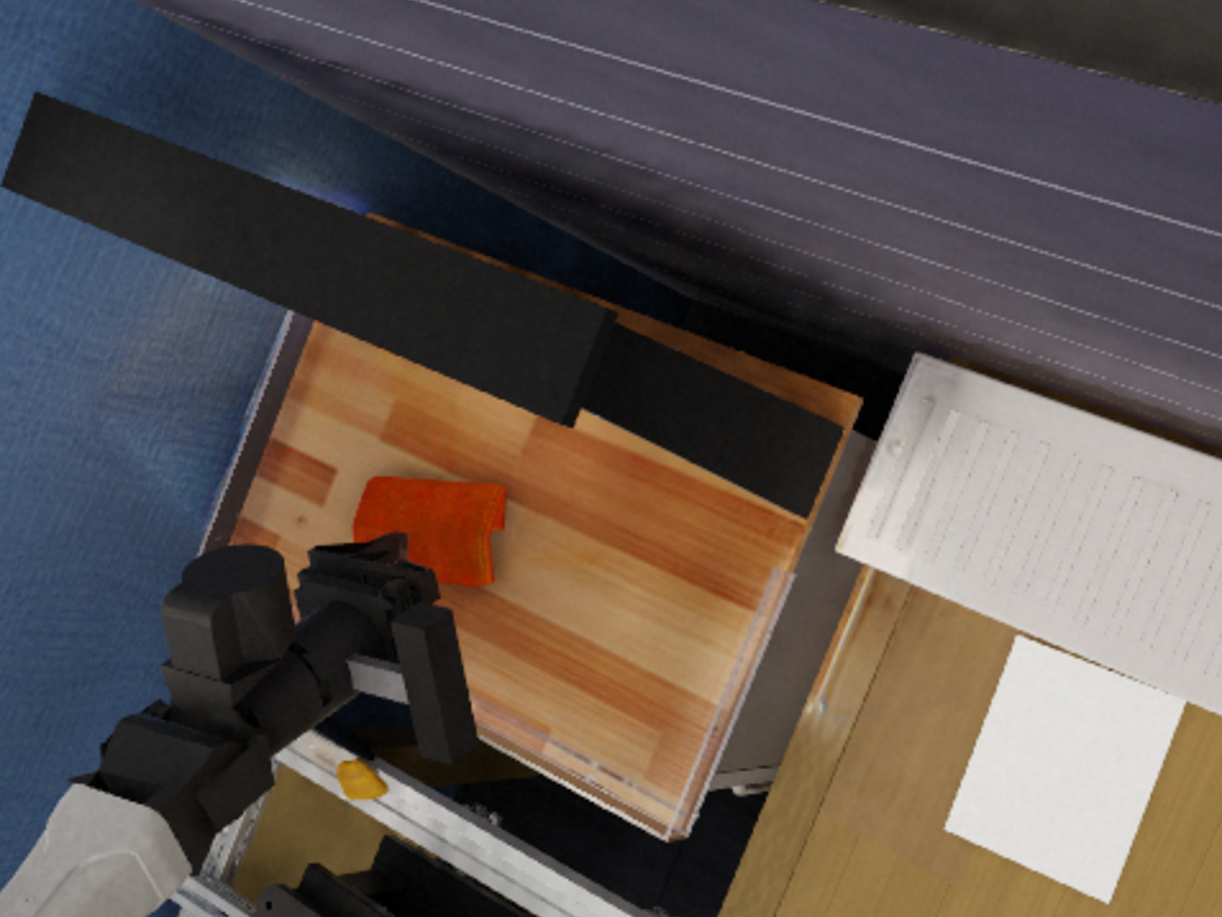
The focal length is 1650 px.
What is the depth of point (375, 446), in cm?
118.2
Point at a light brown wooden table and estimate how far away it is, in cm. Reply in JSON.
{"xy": [879, 592], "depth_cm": 114.5}
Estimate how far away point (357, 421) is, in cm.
119.1
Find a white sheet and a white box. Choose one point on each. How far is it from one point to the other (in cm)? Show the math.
White sheet: at (1049, 731), depth ~ 108.7 cm
White box: at (1064, 562), depth ~ 97.8 cm
Offset across the image ~ 12.0 cm
Depth offset = 108.7 - 97.8 = 10.9 cm
Distance = sqrt(offset across the image**2 + depth offset**2) = sqrt(12.0**2 + 10.9**2) = 16.2 cm
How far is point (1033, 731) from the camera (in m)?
1.09
